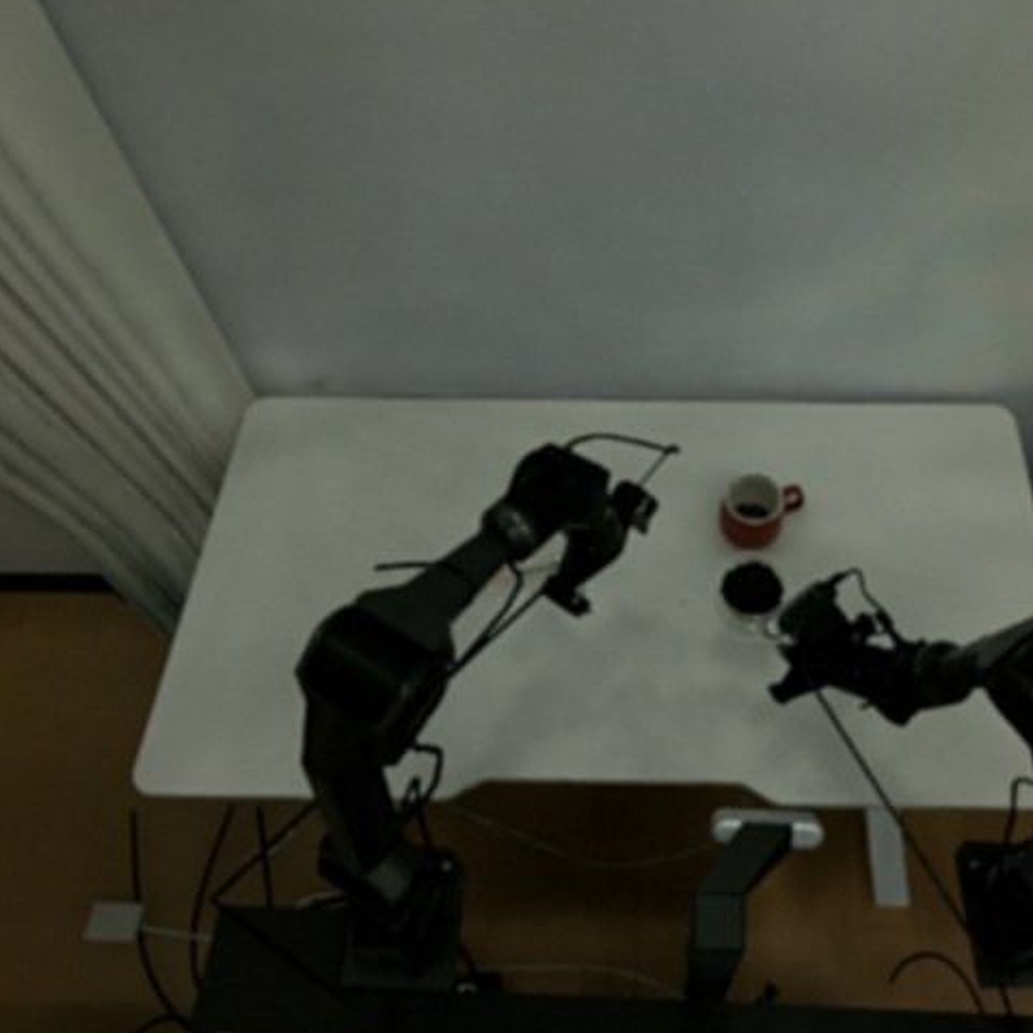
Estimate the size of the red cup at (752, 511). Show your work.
Real size ~ 11.0 cm
Edge pixels: (728, 544), (775, 481)
Size in pixels = sqrt((775 - 728)**2 + (544 - 481)**2) = 79 px
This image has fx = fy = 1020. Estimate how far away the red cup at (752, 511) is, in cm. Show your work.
Depth = focal length * real size / size in pixels = 1020 * 11.0 / 79 = 142.0 cm
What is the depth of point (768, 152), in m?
1.221
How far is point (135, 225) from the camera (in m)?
1.277
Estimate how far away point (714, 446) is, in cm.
155.9
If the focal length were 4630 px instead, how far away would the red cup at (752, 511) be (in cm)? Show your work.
Depth = focal length * real size / size in pixels = 4630 * 11.0 / 79 = 644.7 cm
